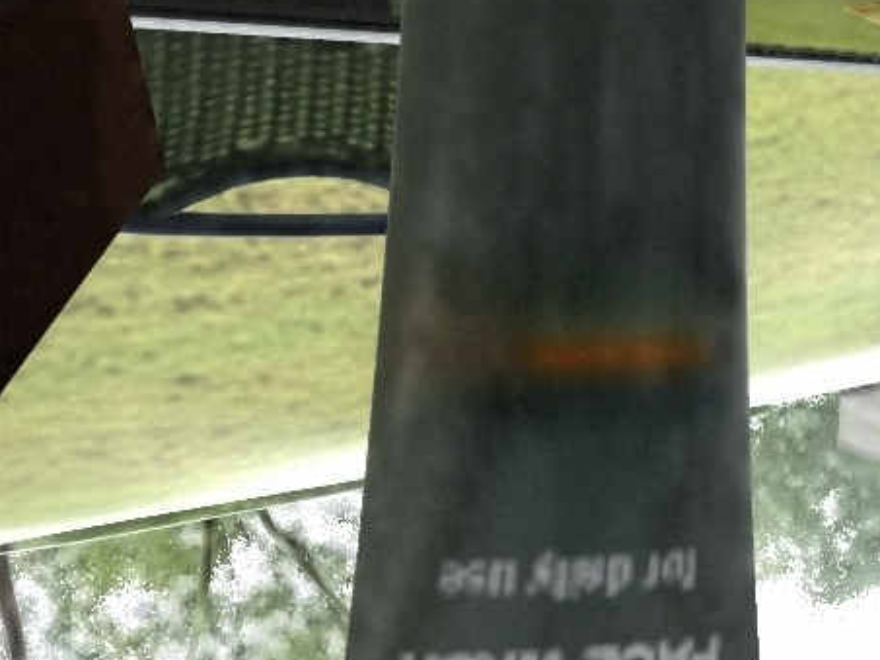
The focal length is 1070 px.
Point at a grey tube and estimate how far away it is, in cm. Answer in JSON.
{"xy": [608, 470], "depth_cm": 11.6}
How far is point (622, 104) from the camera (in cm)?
10.5
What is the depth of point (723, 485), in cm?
12.2
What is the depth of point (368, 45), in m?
0.888
